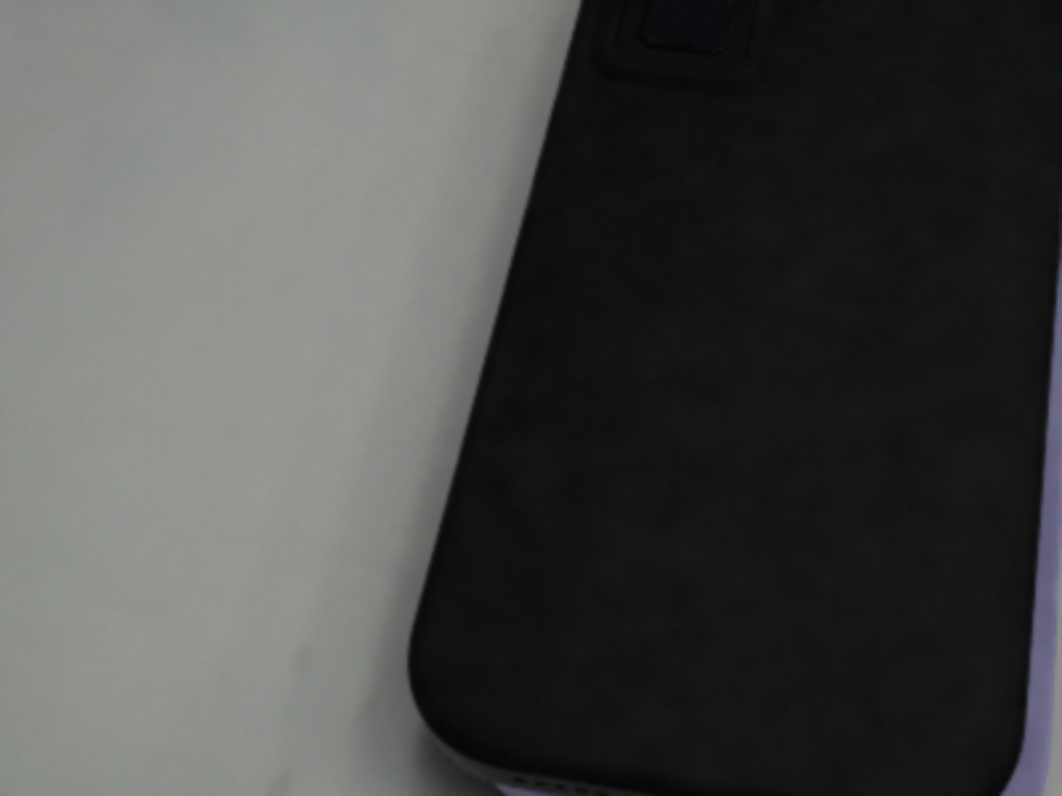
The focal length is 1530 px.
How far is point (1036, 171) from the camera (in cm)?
21.7
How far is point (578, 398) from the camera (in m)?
0.201
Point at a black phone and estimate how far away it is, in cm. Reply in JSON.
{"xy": [773, 392], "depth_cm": 20.1}
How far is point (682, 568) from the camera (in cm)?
19.0
